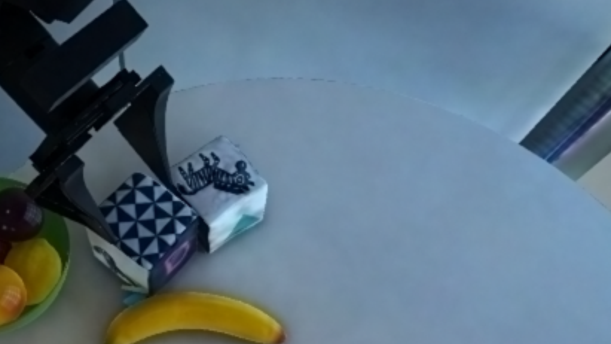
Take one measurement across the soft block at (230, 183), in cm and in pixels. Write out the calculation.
True size ≈ 7.7 cm
Opposite edges: (191, 209), (253, 169)
Apparent size = √((253 - 191)² + (209 - 169)²) = 74 px
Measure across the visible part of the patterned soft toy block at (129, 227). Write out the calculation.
True size ≈ 10.7 cm
Opposite edges: (103, 201), (175, 273)
Apparent size = √((175 - 103)² + (273 - 201)²) = 102 px
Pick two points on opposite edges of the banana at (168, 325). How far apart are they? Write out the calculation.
True size ≈ 15.4 cm
Opposite edges: (105, 335), (263, 312)
Apparent size = √((263 - 105)² + (335 - 312)²) = 160 px
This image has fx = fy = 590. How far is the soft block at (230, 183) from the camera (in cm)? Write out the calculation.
Depth = focal length × true size / apparent size = 590 × 7.7 / 74 = 61.4 cm
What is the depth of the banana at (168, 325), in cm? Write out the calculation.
Depth = focal length × true size / apparent size = 590 × 15.4 / 160 = 56.8 cm
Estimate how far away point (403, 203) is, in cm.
69.9
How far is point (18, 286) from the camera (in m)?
0.51
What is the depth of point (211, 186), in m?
0.59
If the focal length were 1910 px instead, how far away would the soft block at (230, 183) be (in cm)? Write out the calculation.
Depth = focal length × true size / apparent size = 1910 × 7.7 / 74 = 198.7 cm
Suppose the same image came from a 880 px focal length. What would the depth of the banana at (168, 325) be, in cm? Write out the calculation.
Depth = focal length × true size / apparent size = 880 × 15.4 / 160 = 84.7 cm
